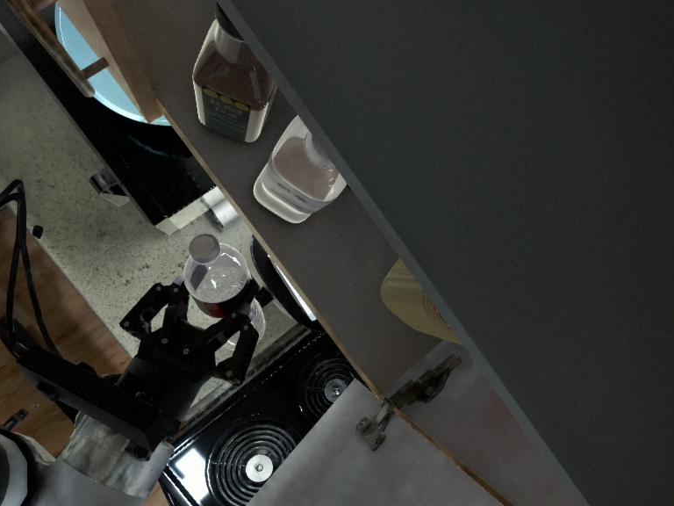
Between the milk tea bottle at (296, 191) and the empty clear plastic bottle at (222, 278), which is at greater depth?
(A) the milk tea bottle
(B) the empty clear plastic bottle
B
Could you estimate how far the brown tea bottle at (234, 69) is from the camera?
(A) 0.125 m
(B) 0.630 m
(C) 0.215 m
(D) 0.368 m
D
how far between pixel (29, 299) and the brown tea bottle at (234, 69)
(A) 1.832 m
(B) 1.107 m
A
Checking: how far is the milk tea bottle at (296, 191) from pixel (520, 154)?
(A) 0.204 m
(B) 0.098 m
A
